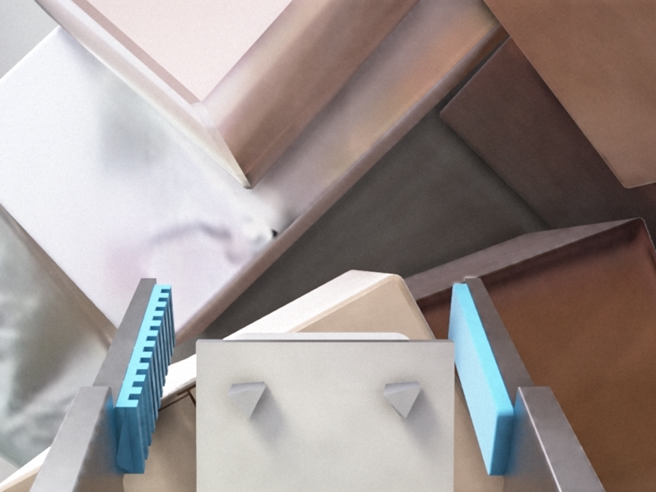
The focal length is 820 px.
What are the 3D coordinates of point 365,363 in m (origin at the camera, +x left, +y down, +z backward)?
(-0.004, 0.012, -0.086)

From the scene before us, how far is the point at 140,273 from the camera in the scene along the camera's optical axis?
330mm

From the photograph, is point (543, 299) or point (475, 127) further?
point (475, 127)

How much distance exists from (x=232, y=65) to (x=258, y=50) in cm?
1.1

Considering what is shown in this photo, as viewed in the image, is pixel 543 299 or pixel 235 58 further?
pixel 543 299

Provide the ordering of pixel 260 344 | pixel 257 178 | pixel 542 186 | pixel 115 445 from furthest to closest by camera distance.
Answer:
pixel 542 186 > pixel 257 178 > pixel 115 445 > pixel 260 344

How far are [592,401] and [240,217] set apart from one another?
0.521ft

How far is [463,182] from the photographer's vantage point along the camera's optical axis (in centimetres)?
50.1

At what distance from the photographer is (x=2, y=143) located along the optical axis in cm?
33.0

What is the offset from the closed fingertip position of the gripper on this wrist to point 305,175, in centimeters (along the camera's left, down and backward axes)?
(0.5, -4.4, -13.6)

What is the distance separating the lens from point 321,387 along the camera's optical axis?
8.6cm

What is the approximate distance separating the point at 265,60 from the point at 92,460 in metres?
0.100

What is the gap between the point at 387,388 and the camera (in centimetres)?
8.6

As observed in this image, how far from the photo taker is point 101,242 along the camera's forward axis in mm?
330

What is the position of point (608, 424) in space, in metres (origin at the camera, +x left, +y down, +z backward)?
(-0.112, 0.071, -0.333)

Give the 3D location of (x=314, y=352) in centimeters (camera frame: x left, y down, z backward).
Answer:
(0.1, 1.1, -8.6)

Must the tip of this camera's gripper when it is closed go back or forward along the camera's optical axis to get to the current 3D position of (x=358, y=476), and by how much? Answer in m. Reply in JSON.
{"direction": "back", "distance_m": 0.111}

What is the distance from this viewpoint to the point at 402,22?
337 mm

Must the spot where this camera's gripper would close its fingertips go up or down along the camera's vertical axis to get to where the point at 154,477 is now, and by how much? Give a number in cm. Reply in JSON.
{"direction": "down", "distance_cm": 3.6}

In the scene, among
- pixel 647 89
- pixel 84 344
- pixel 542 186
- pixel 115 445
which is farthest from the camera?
pixel 84 344

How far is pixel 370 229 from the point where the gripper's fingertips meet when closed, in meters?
0.303

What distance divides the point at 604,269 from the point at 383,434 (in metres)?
0.269

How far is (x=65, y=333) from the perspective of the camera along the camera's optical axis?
0.491m

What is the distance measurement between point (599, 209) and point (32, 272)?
323mm

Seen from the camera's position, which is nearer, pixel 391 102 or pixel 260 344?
pixel 260 344

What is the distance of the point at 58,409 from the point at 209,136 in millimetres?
331

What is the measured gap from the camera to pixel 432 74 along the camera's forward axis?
0.336 metres
